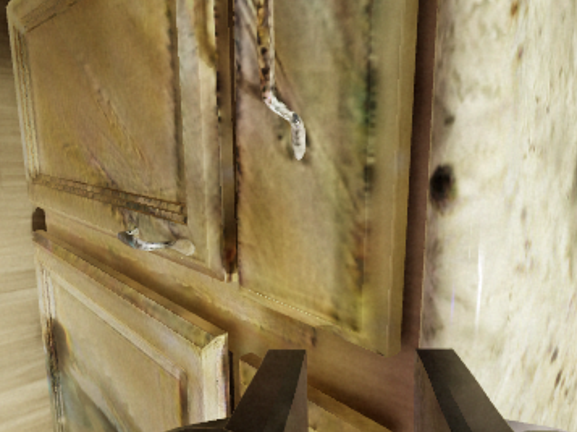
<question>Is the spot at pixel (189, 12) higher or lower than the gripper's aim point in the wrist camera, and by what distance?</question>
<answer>up 181 mm</answer>
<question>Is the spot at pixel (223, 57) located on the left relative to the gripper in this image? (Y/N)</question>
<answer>Y</answer>
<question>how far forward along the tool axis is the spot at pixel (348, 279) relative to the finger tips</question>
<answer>144 mm</answer>
